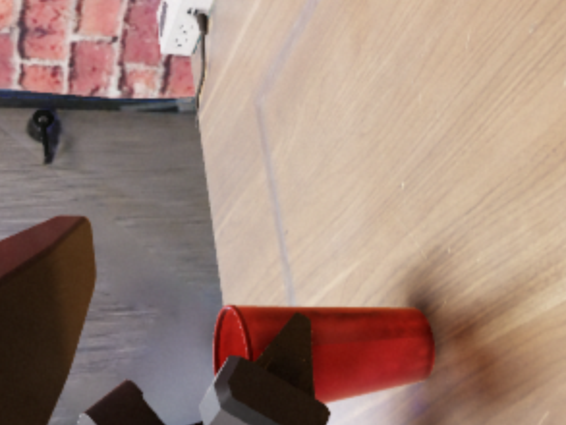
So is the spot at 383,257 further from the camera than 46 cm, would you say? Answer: Yep.
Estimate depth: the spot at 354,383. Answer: 52.8 cm.
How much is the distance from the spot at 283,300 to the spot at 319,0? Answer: 29.8 cm.
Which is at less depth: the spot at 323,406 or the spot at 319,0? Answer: The spot at 323,406.
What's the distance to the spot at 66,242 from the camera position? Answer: 10.1 cm.
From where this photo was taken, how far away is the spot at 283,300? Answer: 81.7 cm.
